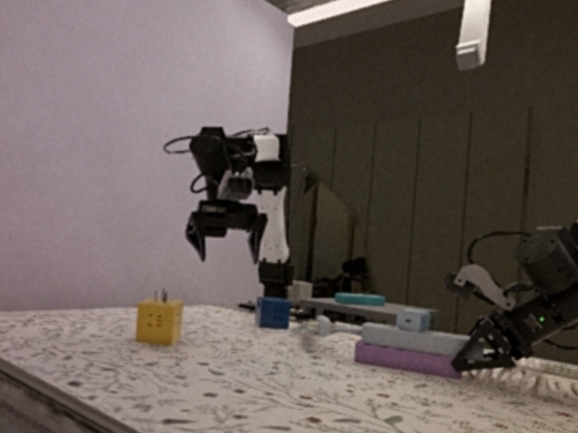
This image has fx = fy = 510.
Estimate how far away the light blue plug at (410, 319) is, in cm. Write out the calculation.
Real size ≈ 4.7 cm
Edge pixels: (397, 318), (429, 322)
Apparent size = √((429 - 397)² + (322 - 318)²) = 32 px
Distance = focal length × real size / apparent size = 510 × 4.7 / 32 = 74.9 cm
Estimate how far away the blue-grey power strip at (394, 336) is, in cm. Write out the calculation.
Real size ≈ 16.3 cm
Edge pixels: (351, 331), (463, 346)
Apparent size = √((463 - 351)² + (346 - 331)²) = 113 px
Distance = focal length × real size / apparent size = 510 × 16.3 / 113 = 73.6 cm
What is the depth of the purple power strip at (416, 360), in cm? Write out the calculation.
Real size ≈ 14.1 cm
Edge pixels: (354, 350), (453, 367)
Apparent size = √((453 - 354)² + (367 - 350)²) = 100 px
Distance = focal length × real size / apparent size = 510 × 14.1 / 100 = 71.9 cm
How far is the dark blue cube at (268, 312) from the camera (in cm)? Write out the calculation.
Real size ≈ 7.3 cm
Edge pixels: (255, 312), (290, 312)
Apparent size = 290 - 255 = 35 px
Distance = focal length × real size / apparent size = 510 × 7.3 / 35 = 106.4 cm
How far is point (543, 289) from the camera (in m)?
0.667
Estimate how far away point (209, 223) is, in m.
0.864
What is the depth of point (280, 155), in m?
1.203
